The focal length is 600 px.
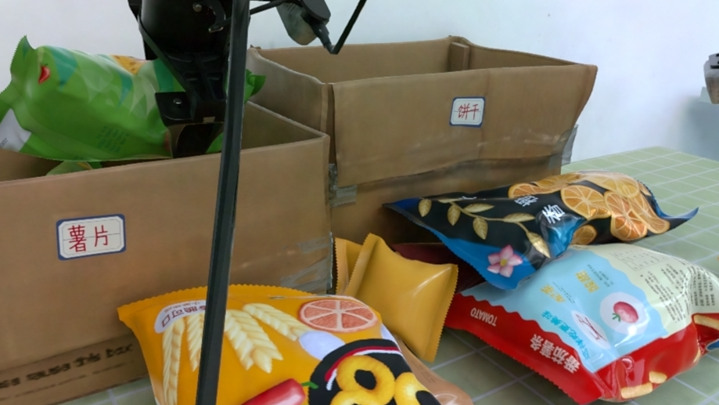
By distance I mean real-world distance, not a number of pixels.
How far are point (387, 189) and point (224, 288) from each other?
0.364m

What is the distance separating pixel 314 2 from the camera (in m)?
0.395

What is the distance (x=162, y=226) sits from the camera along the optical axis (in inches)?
14.38

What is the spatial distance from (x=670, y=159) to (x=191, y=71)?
0.810m

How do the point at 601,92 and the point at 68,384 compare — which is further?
the point at 601,92

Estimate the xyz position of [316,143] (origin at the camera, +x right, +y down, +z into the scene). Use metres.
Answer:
(-0.030, -0.040, 0.411)

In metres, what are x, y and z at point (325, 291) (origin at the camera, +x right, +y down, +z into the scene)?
(-0.026, 0.068, 0.457)

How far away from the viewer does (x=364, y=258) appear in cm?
46.2

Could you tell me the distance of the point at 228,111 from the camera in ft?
0.489

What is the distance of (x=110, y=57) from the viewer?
0.439 meters

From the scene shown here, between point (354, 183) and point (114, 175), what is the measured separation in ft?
0.629

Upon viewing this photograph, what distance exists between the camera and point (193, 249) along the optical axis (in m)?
0.381

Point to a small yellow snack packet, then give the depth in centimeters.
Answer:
(420, 310), 42.8 centimeters

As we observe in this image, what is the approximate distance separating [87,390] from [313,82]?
0.857 feet

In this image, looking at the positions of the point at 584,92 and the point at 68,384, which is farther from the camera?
the point at 584,92

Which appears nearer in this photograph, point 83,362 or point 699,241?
point 83,362

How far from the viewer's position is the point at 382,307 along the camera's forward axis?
0.435 m

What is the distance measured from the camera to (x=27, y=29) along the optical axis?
48.1 cm
